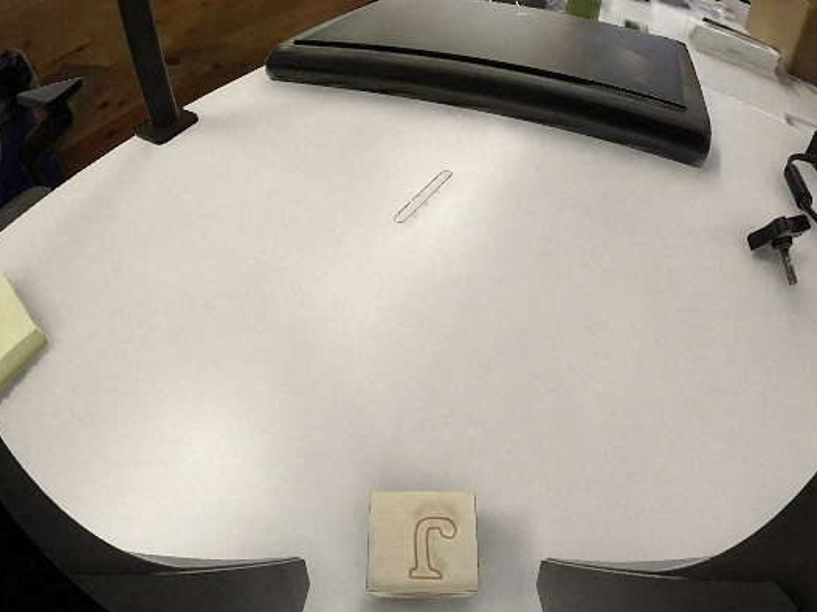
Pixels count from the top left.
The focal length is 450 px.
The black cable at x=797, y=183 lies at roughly twenty-six centimetres from the camera.
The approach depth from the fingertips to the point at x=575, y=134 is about twenty-four centimetres.
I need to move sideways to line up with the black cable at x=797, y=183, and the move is twenty-eight centimetres to the right.
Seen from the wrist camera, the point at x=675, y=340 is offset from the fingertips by eleven centimetres to the right.
